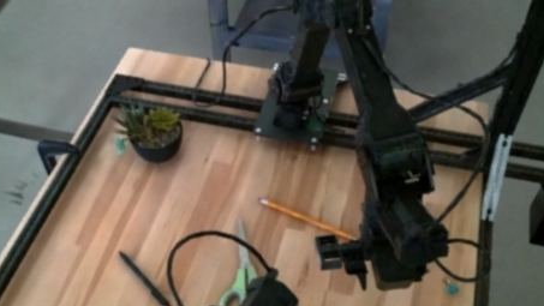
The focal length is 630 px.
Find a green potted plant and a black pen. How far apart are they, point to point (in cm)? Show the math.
Green potted plant: pixel (159, 137), depth: about 114.7 cm
Black pen: pixel (135, 268), depth: about 102.7 cm
Gap in the image plane: about 22.4 cm
Depth gap = 114.7 - 102.7 = 12.0 cm
Straight-line distance = sqrt(gap in the image plane^2 + depth gap^2) = sqrt(22.4^2 + 12.0^2) = 25.4 cm
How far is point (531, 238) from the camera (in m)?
1.322
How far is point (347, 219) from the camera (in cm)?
108.3
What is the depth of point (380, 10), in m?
2.095
